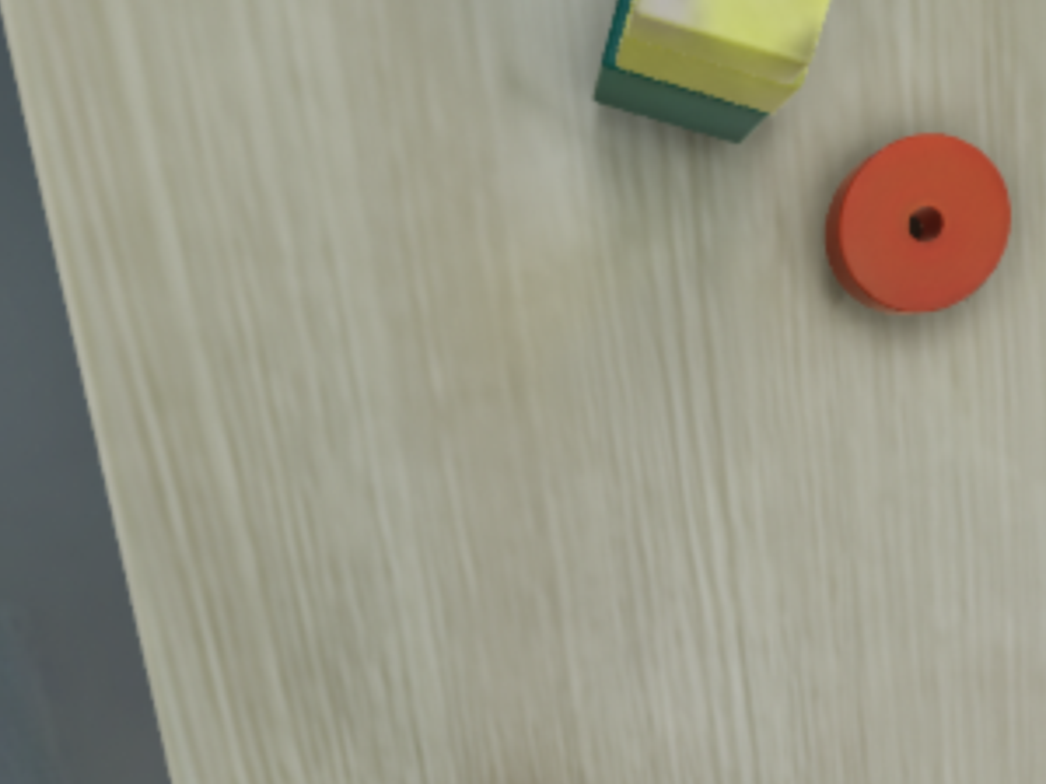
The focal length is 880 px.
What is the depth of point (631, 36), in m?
0.147
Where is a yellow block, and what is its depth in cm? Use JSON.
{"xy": [655, 61], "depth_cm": 15.6}
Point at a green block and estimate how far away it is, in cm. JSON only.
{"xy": [736, 127], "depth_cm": 18.0}
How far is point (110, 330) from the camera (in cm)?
19.8
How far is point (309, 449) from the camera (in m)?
0.203
